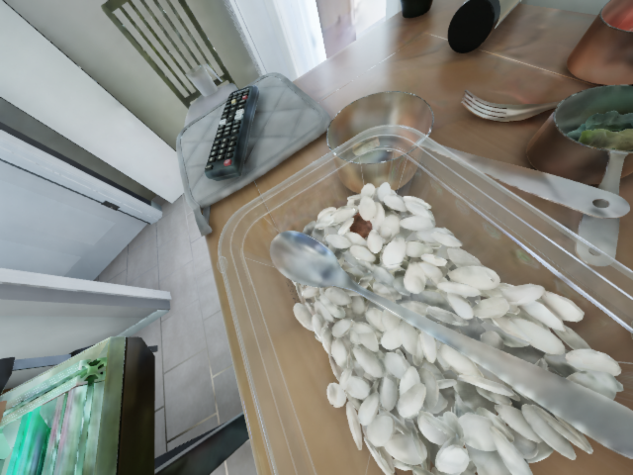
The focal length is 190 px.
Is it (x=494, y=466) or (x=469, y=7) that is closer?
(x=494, y=466)

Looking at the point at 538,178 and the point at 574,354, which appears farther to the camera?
the point at 538,178

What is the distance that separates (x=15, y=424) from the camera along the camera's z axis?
306mm

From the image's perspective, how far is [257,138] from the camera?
0.258m

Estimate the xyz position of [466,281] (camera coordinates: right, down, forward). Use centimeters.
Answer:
(7.7, 2.3, 9.8)

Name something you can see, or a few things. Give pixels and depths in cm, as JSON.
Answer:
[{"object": "black tv remote", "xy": [235, 147], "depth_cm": 22.2}, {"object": "grey pot holder", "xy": [293, 110], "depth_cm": 25.9}, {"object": "metal cup", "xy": [584, 193], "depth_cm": 8.7}, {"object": "fork", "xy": [508, 113], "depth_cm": 17.7}, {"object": "metal utensil", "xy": [302, 268], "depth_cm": 13.7}, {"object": "pumpkin seed", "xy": [471, 427], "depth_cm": 8.2}]

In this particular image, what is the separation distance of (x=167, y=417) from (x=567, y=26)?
70.08 inches

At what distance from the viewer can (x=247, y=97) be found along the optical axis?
26.4 cm

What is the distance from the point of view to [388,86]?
242mm

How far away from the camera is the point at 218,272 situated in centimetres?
19.6

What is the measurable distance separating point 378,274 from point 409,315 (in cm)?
3.4

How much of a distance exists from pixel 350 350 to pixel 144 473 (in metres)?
0.503

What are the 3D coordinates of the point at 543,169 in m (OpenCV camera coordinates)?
(0.173, -0.052, 0.145)

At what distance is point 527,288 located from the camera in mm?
84

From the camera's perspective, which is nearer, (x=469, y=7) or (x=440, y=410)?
(x=440, y=410)

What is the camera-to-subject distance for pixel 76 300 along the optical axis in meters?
0.894

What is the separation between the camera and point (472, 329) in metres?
0.097

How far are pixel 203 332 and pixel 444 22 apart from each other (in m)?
1.512
